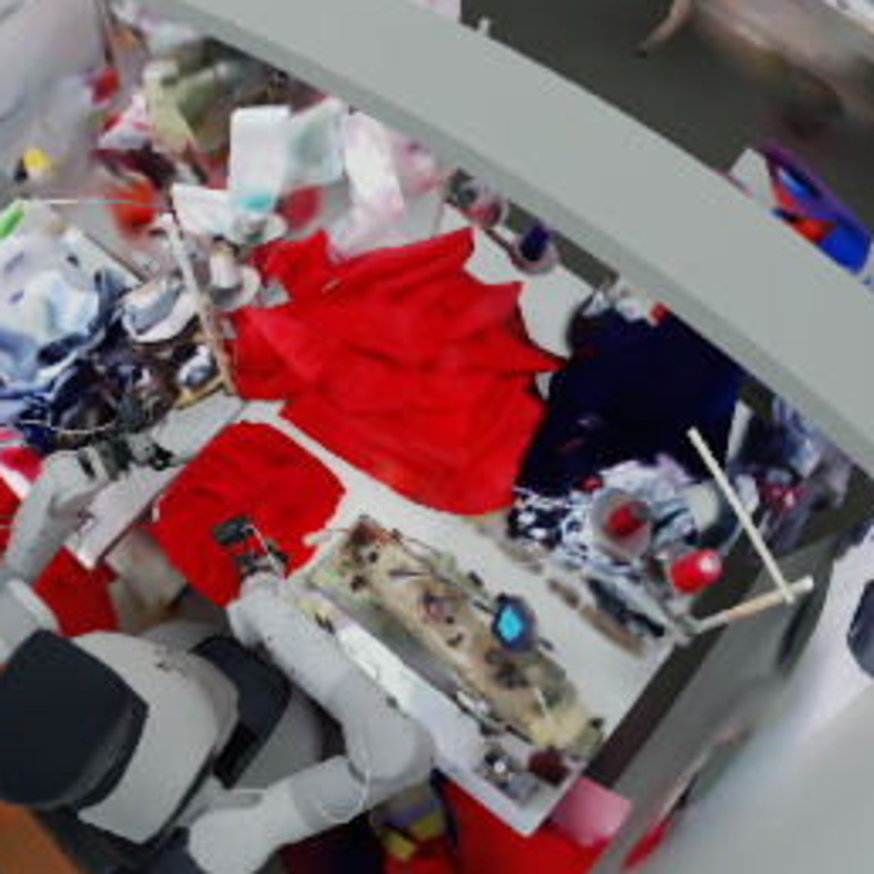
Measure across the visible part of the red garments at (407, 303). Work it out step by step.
True size ≈ 56.5 cm
Edge pixels: (230, 312), (517, 298)
Apparent size = √((517 - 230)² + (312 - 298)²) = 287 px
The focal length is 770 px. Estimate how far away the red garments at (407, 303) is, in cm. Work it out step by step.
Distance = focal length · true size / apparent size = 770 · 56.5 / 287 = 151.6 cm
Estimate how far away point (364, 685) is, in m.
1.063
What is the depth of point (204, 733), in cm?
108.9
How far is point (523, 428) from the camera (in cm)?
151.1
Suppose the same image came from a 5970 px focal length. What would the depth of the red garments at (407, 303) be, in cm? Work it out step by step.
Distance = focal length · true size / apparent size = 5970 · 56.5 / 287 = 1175.3 cm
